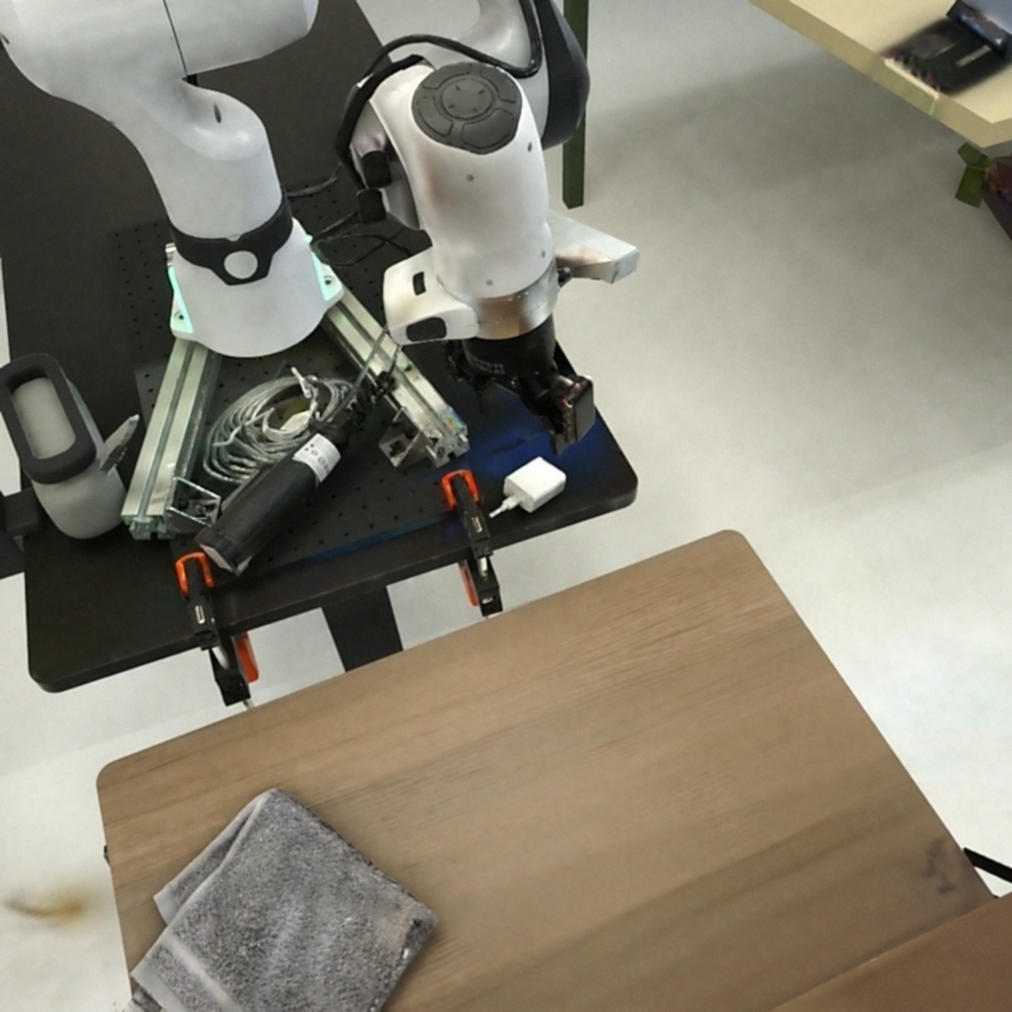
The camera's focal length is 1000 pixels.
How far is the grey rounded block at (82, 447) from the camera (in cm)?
101.1
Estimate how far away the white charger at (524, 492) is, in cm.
97.6
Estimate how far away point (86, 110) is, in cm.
149.3
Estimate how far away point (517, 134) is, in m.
0.612
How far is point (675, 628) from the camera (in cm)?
91.1
